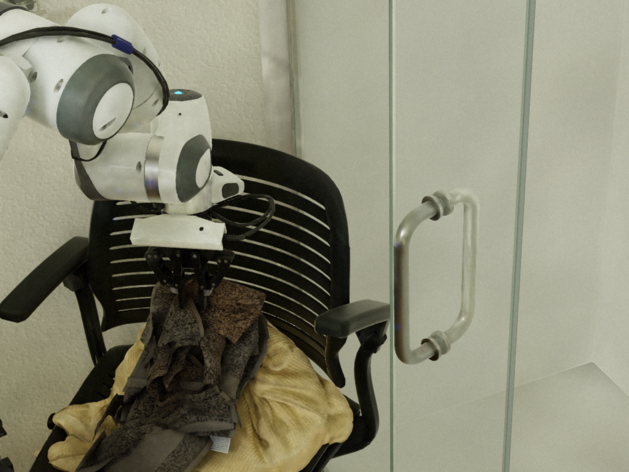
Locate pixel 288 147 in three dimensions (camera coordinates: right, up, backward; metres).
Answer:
(-0.047, 0.161, -2.595)

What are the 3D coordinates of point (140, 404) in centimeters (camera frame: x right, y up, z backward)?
(-27.0, -26.1, -221.3)

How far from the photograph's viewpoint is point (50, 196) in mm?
2438

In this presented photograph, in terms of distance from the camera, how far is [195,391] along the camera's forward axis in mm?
2212

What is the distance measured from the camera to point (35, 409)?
2645 millimetres

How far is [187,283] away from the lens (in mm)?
2209

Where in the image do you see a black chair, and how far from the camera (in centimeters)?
[371,330], 223.7 centimeters

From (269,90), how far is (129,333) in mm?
527

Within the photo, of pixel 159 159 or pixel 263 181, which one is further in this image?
pixel 263 181

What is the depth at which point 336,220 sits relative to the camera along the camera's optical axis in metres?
2.19

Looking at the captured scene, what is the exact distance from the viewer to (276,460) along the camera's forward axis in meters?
2.19

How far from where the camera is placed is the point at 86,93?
5.082ft

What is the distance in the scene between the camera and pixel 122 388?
93.95 inches

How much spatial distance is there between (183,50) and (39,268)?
17.26 inches

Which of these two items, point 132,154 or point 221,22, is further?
point 221,22

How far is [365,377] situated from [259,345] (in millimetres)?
177

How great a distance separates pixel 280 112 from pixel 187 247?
0.57 meters

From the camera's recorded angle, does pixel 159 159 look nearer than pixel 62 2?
Yes
